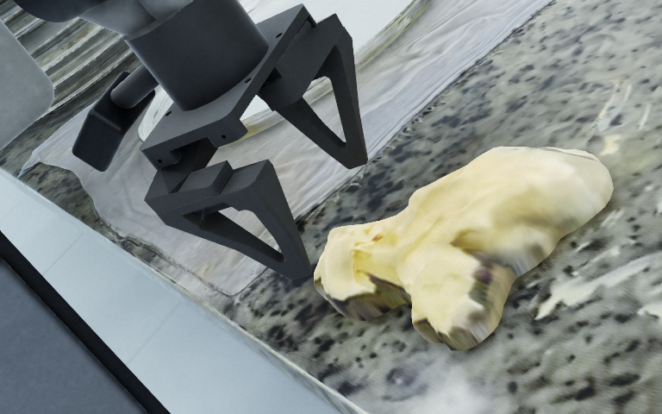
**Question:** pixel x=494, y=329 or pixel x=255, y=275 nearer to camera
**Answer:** Pixel x=494, y=329 is nearer.

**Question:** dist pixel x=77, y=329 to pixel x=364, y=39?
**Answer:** Approximately 37.2cm.

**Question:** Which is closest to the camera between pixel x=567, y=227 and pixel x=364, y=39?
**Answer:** Pixel x=567, y=227, by the look of it.

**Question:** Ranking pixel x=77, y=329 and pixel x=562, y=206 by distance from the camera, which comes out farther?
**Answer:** Farther: pixel x=77, y=329

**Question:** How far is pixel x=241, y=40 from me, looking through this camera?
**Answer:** Depth: 52.2cm.

